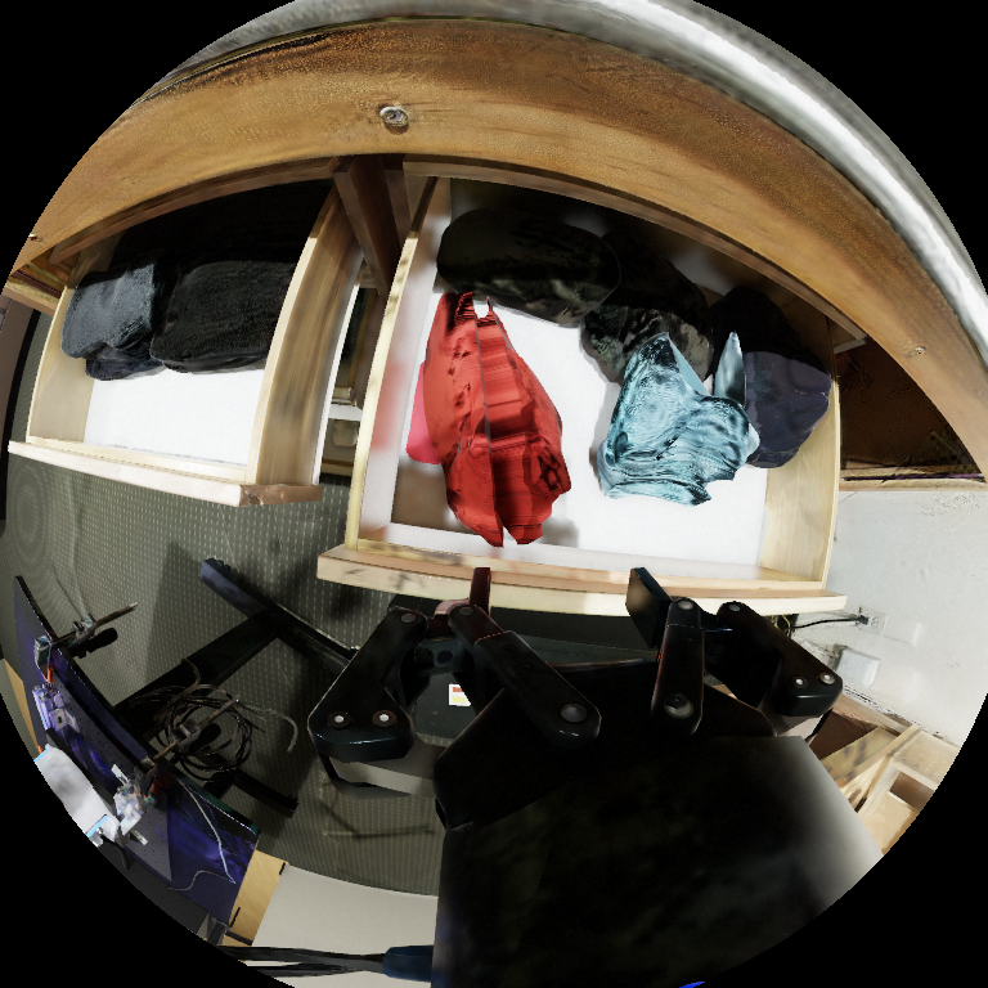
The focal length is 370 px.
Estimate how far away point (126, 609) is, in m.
0.396
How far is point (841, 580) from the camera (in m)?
0.837
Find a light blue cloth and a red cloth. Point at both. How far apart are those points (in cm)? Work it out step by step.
Light blue cloth: at (664, 452), depth ≈ 38.2 cm
Red cloth: at (493, 385), depth ≈ 37.9 cm
Difference in the image plane ≈ 20.5 cm
Depth difference = 38.2 - 37.9 = 0.3 cm
Distance = √(difference in the image plane² + depth difference²) = √(20.5² + 0.3²) = 20.5 cm
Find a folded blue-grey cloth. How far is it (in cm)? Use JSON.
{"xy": [149, 284], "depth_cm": 28.3}
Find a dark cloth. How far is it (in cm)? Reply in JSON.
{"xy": [516, 275], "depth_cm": 36.9}
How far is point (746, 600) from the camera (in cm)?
29.2
